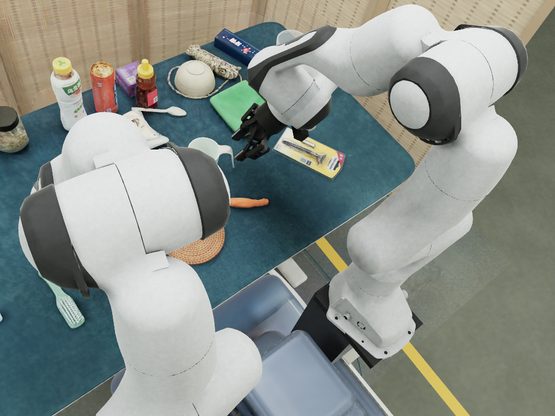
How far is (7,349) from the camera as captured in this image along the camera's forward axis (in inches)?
42.44

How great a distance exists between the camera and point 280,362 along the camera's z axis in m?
1.150

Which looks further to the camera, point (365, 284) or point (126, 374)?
point (365, 284)

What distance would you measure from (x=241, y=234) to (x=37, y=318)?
487 millimetres

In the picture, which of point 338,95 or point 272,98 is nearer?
point 272,98

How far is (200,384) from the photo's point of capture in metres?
0.634

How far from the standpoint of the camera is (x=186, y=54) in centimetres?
159.1

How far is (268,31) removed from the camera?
5.597 ft

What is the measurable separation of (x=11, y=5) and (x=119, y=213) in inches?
61.67

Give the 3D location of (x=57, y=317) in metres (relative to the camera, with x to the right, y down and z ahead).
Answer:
(-0.469, 0.232, 1.128)

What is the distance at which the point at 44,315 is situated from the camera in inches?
44.29

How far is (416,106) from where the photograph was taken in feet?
2.223

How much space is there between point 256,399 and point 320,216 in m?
0.489

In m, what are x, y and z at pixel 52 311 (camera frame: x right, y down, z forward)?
(-0.481, 0.222, 1.132)

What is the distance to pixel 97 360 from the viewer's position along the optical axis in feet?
3.598

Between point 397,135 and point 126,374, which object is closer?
point 126,374

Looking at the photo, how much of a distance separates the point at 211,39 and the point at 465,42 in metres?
1.717
